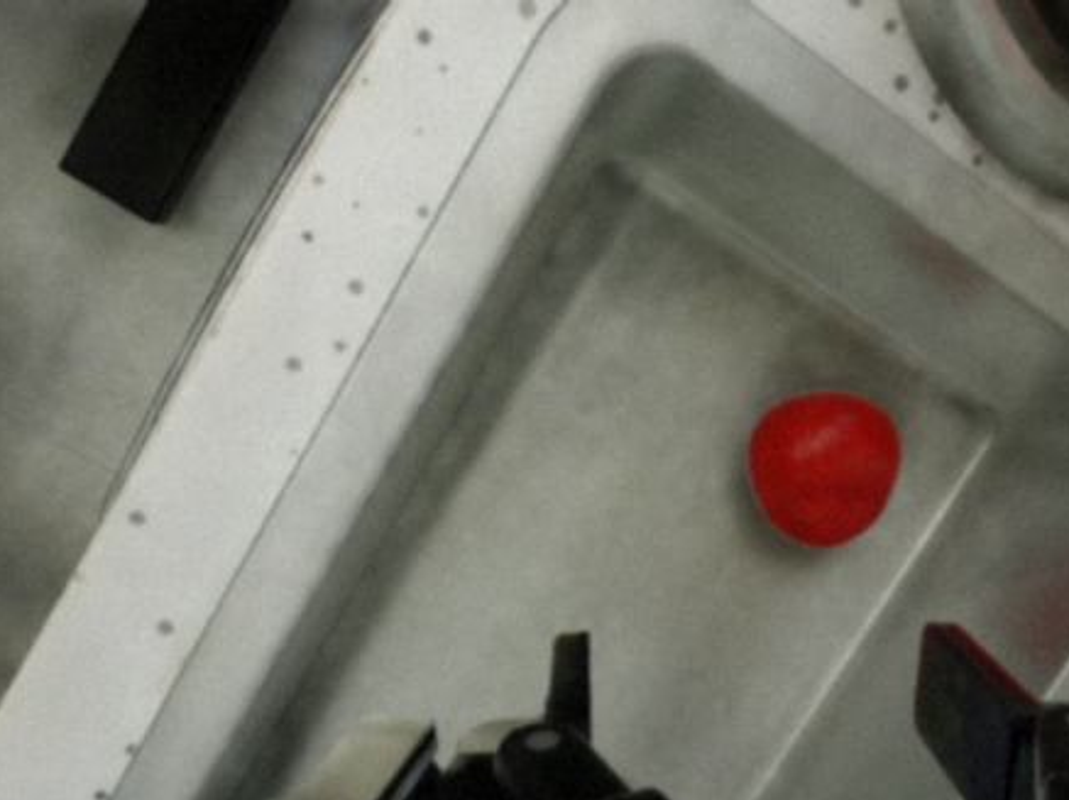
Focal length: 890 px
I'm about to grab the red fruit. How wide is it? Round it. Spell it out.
four centimetres

